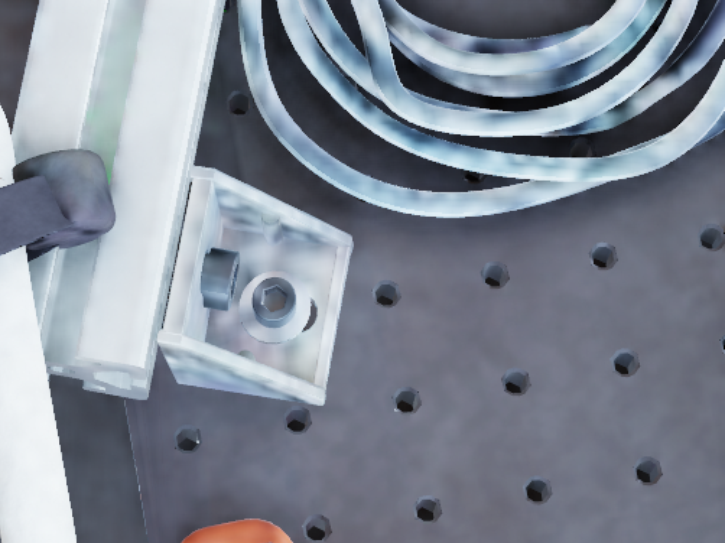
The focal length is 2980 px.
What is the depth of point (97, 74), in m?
0.662
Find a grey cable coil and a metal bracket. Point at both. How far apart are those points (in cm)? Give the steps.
Grey cable coil: at (511, 71), depth ≈ 67.3 cm
Metal bracket: at (236, 249), depth ≈ 67.4 cm
Gap in the image plane ≈ 7.4 cm
Depth gap = 67.4 - 67.3 = 0.1 cm
Straight-line distance = √(gap in the image plane² + depth gap²) = √(7.4² + 0.1²) = 7.4 cm
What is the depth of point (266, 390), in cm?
66.5
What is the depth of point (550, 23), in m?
0.693
